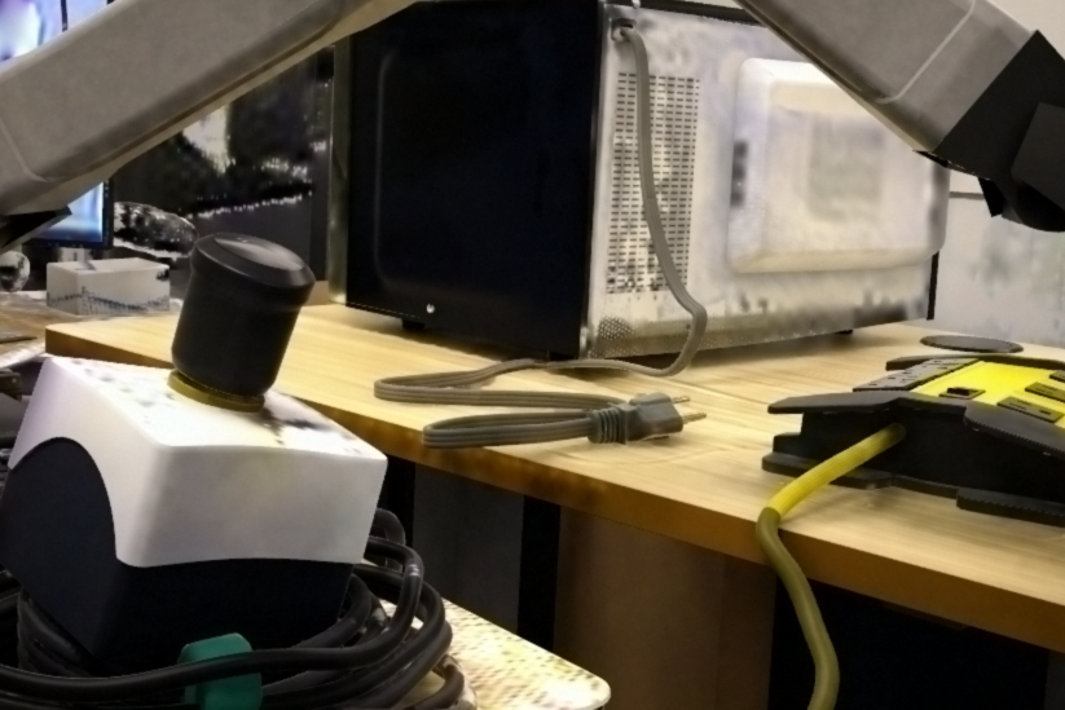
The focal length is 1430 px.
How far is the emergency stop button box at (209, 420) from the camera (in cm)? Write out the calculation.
True span ~ 11.5 cm
Edge pixels: (147, 653), (258, 238)
Span in pixels = sqrt((258 - 147)**2 + (653 - 238)**2) = 430 px
Distance from the camera = focal length * true span / span in pixels = 1430 * 11.5 / 430 = 38.2 cm
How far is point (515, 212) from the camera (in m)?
0.990
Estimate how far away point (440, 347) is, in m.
1.075
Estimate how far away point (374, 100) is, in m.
1.107
